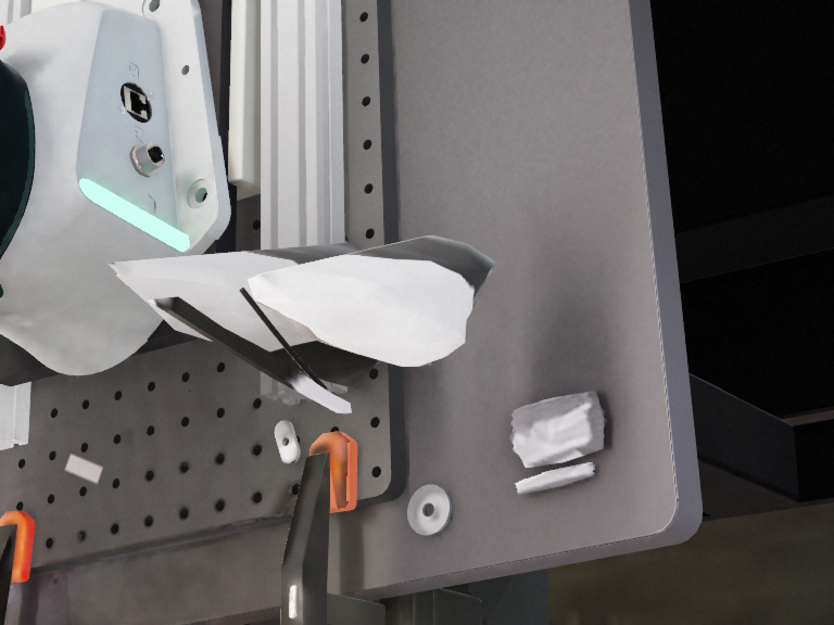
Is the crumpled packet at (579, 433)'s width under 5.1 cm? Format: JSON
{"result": true}
